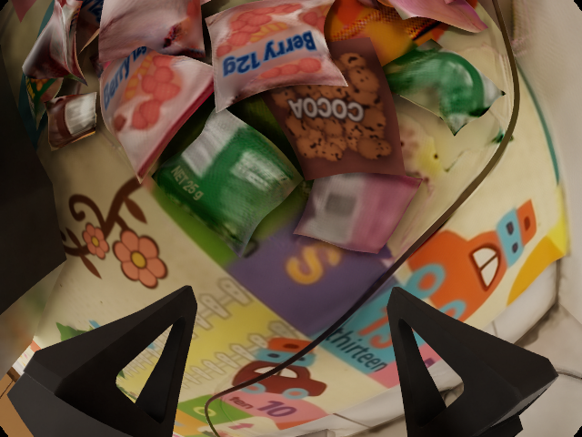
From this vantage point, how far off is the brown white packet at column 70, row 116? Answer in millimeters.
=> 140 mm.
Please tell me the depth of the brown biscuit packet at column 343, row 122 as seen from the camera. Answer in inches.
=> 5.6 in.
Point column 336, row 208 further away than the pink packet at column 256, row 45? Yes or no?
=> Yes.
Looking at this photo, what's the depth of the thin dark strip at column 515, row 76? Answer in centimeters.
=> 11.4 cm.
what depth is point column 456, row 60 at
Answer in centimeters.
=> 11.8 cm.
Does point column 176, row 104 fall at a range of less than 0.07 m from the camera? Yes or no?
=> No.
